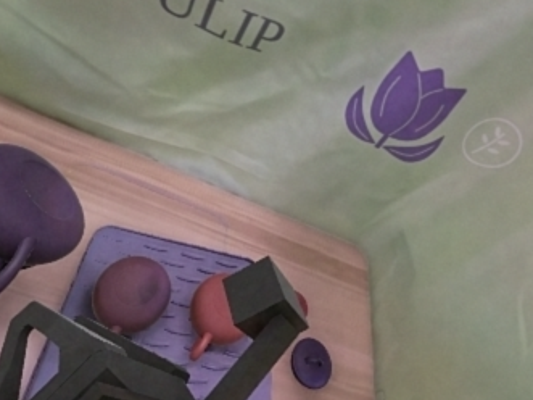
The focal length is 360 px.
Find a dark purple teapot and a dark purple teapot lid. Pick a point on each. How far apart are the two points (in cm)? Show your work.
Dark purple teapot: at (4, 207), depth ≈ 22.6 cm
Dark purple teapot lid: at (313, 370), depth ≈ 46.6 cm
Offset in the image plane ≈ 32.3 cm
Depth offset = 46.6 − 22.6 = 24.0 cm
Total distance = √(offset in the image plane² + depth offset²) = √(32.3² + 24.0²) = 40.2 cm
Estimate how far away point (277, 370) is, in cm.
46.0
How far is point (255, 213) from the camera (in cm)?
60.1
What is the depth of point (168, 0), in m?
0.379
